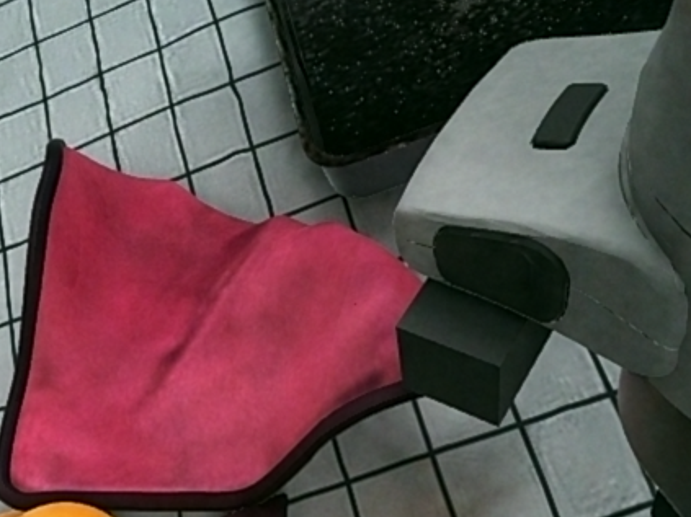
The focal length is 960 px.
[request] In this picture, how far from the camera is the surface at (x=59, y=214)? Answer in a sentence.
[reply] The depth is 44.4 cm.
[request] In this picture, how far from the camera is the surface at (x=147, y=186)? Answer in a sentence.
[reply] The depth is 50.1 cm.
[request] In this picture, how far from the camera is the pink cloth located at (x=154, y=318)? Answer in a sentence.
[reply] The depth is 45.4 cm.
[request] In this picture, how far from the camera is the surface at (x=111, y=260)? Answer in a sentence.
[reply] The depth is 48.2 cm.
[request] In this picture, how far from the camera is the surface at (x=634, y=188)? Answer in a sentence.
[reply] The depth is 18.2 cm.
[request] In this picture, how far from the camera is the surface at (x=629, y=28)? Answer in a sentence.
[reply] The depth is 48.3 cm.
